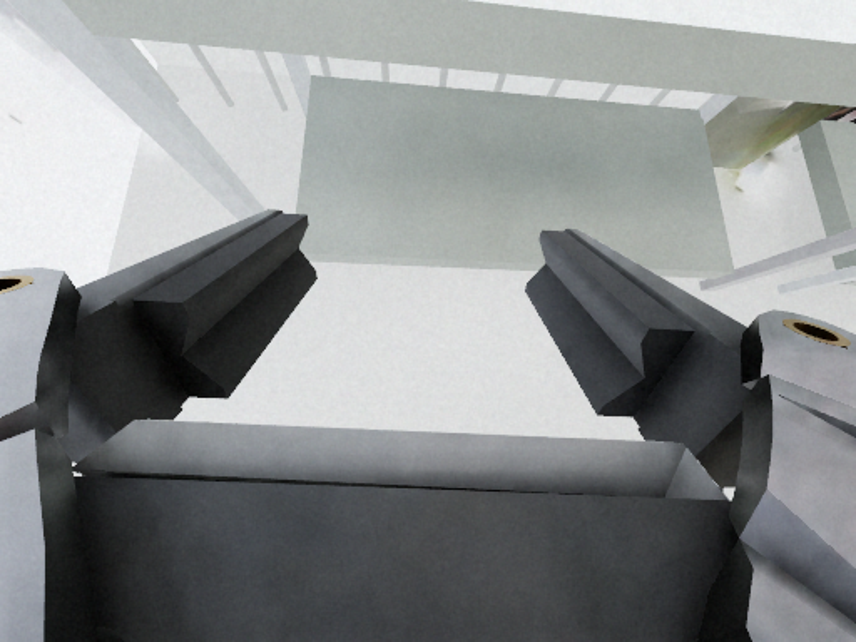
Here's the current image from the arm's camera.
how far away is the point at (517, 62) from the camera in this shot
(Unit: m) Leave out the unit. 0.257
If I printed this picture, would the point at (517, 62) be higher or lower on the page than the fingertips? higher
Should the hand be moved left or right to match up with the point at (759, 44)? right
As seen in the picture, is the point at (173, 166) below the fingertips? no
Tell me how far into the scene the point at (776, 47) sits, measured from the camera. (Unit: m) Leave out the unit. 0.243
